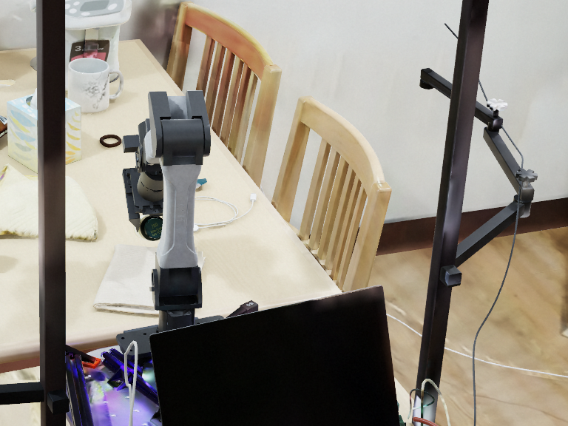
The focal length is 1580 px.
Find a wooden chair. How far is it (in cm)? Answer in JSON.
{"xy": [353, 186], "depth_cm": 343.7}
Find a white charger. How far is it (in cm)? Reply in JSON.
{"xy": [251, 200], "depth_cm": 335.3}
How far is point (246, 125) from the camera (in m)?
3.913
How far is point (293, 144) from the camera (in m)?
3.645
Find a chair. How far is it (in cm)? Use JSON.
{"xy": [249, 58], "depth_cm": 386.8}
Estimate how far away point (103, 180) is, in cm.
337.8
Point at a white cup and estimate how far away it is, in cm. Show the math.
Pixel: (95, 85)
Endpoints: (96, 58), (96, 113)
Apparent size = 113 - 58 = 55 px
Real size: about 13.1 cm
Depth = focal length * real size / apparent size = 1580 * 13.1 / 55 = 376.3 cm
